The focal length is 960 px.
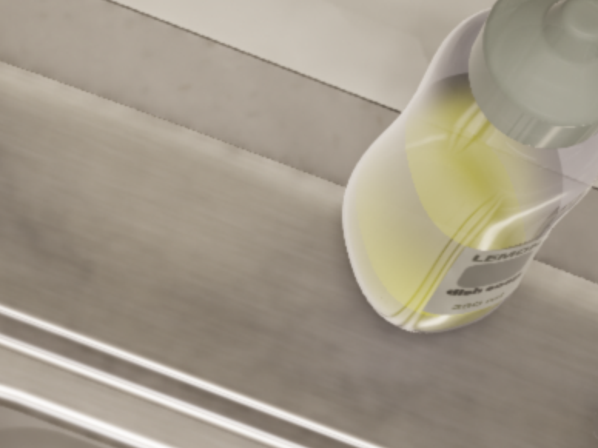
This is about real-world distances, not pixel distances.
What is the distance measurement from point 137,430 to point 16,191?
83 mm

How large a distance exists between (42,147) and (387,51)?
113mm

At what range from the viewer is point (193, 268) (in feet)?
0.987

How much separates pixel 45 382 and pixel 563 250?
170 millimetres

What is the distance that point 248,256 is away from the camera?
11.91 inches

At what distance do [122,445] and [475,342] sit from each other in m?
0.114

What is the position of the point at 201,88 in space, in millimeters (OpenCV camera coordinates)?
(-32, -45, 321)

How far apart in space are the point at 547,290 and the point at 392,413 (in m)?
0.064

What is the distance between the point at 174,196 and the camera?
0.306 meters

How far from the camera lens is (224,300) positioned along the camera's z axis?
0.980 ft

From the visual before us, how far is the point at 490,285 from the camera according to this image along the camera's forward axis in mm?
244

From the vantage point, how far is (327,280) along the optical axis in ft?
0.990

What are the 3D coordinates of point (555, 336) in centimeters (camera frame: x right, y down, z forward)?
(8.2, 3.6, 30.0)

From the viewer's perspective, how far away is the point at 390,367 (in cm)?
29.6

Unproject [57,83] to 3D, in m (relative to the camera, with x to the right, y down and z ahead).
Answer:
(-0.078, -0.045, 0.317)

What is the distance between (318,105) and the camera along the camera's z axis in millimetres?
321

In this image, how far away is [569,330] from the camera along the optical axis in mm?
301

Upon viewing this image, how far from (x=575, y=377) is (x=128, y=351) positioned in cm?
13.9
